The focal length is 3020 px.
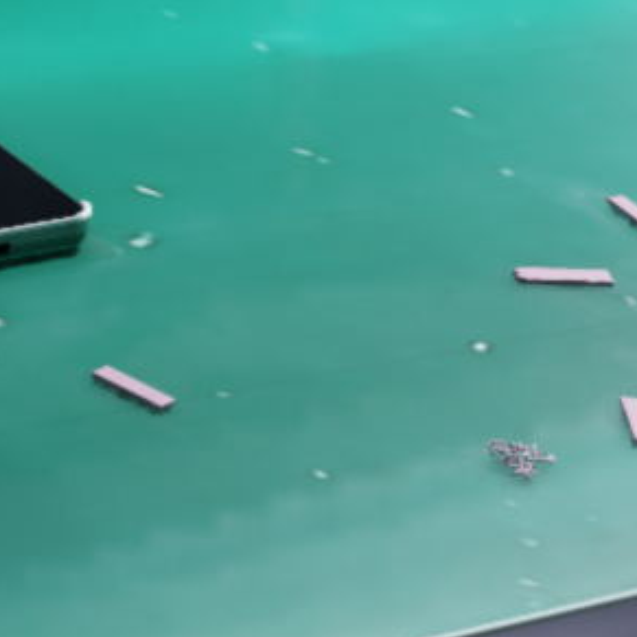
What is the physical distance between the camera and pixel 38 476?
80.6 cm

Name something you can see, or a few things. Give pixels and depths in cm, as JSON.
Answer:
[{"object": "pink plastic scraps", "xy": [607, 279], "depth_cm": 96.0}]

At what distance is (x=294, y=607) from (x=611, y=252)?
0.267 meters

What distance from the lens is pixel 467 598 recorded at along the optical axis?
772mm

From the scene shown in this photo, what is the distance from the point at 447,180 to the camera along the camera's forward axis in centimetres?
102.7

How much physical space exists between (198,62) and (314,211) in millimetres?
135

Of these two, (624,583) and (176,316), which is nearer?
(624,583)

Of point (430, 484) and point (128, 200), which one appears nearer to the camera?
point (430, 484)

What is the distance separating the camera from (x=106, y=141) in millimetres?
1025

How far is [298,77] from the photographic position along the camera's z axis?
1101mm

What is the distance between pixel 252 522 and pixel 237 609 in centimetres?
4.6

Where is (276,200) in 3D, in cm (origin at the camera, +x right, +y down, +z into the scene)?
(-1.4, -3.9, 99.5)

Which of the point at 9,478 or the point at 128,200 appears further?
the point at 128,200

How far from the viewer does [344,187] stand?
39.83 inches

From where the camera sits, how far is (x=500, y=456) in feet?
2.776

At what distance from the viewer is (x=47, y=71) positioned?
3.539ft

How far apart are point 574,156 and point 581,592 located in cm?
30.7

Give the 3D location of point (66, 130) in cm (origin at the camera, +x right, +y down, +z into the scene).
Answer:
(-8.6, -6.4, 103.0)
